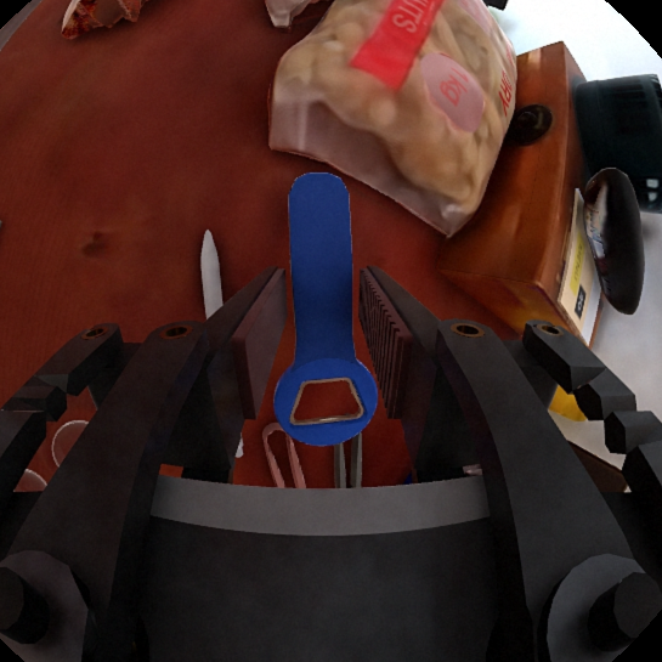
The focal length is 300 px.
- The surface at [397, 407] and the dark tin @ [599, 142]: how much farther off is the second one in millimeters? Answer in JSON.
- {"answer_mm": 71}
- The blue bottle opener @ [323, 343] and the leaflet @ [575, 283]: how much farther off is the second one in millimeters? Answer in JSON.
- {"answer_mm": 38}
- The surface at [247, 137] and the surface at [564, 403]: how much farther off is the second one in millimeters? Answer in JSON.
- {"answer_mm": 61}
- For this image, determine the depth of the glasses case @ [626, 270]. I need it in millimeters. Answer in JSON.
- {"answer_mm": 141}
- How far does the camera sit from the surface at [47, 225] in millimeters? Answer in JSON.
- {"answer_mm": 108}
- which is nearer, the pink thread snips @ [290, 451] or the surface at [125, 128]
Answer in JSON.
- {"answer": "surface at [125, 128]"}
